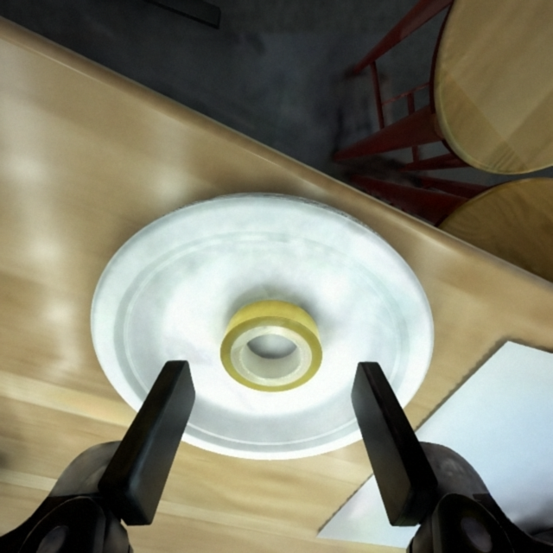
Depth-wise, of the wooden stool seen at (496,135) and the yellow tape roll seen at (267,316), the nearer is the yellow tape roll.
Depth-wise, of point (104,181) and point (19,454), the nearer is point (104,181).
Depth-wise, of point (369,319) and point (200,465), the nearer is point (369,319).
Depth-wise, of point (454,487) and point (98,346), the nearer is point (454,487).
